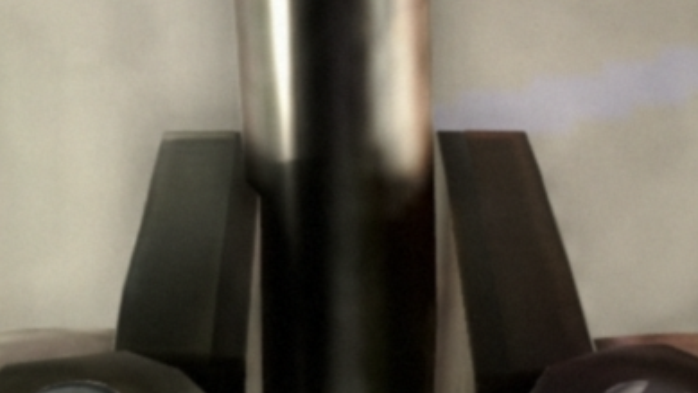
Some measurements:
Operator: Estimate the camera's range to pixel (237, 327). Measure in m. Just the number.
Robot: 0.083
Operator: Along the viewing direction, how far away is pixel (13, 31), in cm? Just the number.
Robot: 12.1
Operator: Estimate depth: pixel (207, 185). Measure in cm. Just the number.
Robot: 10.0
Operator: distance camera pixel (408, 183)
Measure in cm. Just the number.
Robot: 9.9
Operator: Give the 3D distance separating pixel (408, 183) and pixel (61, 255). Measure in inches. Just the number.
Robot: 1.6
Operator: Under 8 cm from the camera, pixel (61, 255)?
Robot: no
